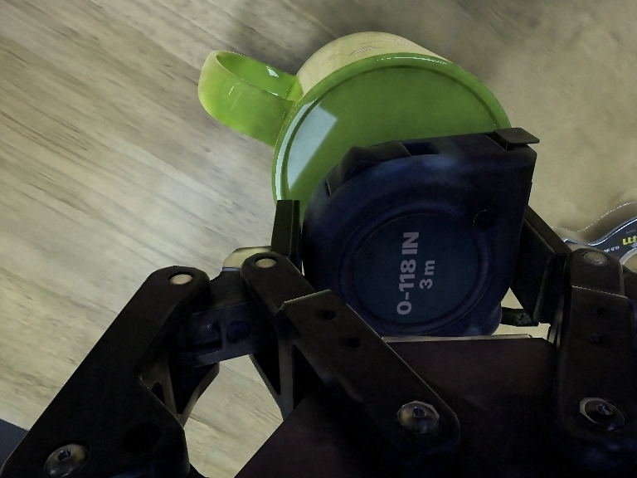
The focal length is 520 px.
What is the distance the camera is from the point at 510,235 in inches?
5.42

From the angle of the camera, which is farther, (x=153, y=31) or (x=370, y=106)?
(x=153, y=31)

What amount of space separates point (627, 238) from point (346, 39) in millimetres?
182

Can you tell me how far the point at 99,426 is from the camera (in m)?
0.076

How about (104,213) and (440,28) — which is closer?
(440,28)

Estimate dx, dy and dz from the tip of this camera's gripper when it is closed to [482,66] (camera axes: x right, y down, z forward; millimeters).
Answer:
(55, -78, 82)

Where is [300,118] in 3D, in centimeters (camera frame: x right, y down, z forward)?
(-0.6, -3.9, 16.6)

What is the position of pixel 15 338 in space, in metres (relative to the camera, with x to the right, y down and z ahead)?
(-0.187, 0.061, 0.319)

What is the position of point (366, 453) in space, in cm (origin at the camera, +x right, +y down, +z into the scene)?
(0.7, 3.1, 7.3)

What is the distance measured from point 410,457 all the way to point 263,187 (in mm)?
222

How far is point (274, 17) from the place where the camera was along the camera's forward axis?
24.2 centimetres

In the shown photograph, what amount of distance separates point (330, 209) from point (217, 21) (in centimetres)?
15.4

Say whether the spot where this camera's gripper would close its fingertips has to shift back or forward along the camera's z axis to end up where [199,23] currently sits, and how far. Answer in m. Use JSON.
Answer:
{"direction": "forward", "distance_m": 0.073}

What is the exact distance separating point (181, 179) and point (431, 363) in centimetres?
21.3

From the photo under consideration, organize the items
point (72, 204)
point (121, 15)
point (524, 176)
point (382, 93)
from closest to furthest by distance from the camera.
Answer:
1. point (524, 176)
2. point (382, 93)
3. point (121, 15)
4. point (72, 204)

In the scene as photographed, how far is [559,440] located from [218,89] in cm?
15.2

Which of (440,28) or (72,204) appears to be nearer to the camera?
(440,28)

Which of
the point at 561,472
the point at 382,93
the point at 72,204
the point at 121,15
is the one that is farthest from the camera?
the point at 72,204

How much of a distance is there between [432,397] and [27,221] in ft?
0.908

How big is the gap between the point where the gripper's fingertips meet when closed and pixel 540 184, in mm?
145

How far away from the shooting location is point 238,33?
24.5 cm

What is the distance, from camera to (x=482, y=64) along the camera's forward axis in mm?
251

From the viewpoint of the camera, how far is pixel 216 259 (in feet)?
0.972

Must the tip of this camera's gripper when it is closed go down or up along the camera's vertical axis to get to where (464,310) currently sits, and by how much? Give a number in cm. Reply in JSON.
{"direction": "down", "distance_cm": 2.6}

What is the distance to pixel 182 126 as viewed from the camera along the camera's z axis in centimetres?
26.3

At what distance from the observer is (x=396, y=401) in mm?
74

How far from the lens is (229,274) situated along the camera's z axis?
0.411 feet
